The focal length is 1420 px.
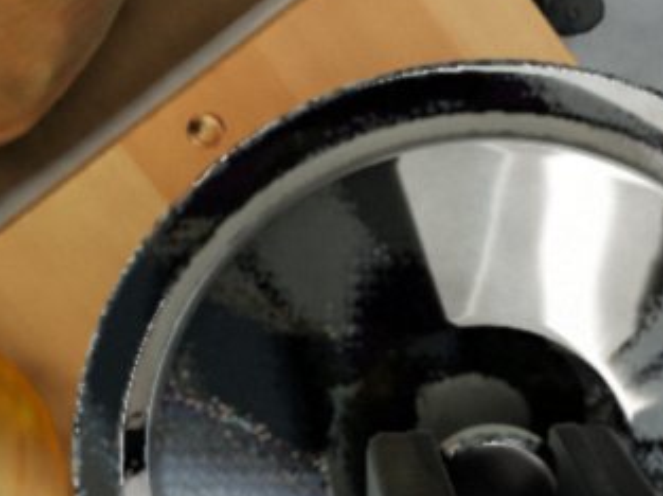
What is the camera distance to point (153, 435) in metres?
0.174

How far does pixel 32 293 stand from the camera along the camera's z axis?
266 mm

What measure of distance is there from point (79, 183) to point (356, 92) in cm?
11.1

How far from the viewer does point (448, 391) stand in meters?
0.172

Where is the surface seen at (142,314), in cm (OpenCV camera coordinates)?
(-2.2, 0.8, 16.7)

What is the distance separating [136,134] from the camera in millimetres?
259

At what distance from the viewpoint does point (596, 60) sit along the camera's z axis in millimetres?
840

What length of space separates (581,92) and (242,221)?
0.042 m

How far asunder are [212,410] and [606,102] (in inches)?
2.33

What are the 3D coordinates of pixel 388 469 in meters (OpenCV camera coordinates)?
(0.006, 0.024, 0.155)

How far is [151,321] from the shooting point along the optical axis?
0.168 m

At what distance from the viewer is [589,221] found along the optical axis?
0.170 m

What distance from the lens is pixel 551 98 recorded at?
0.164m

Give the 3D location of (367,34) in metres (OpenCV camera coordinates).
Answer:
(0.006, -0.038, 0.257)

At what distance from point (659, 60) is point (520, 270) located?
702 mm

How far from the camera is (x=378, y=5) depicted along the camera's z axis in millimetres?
255
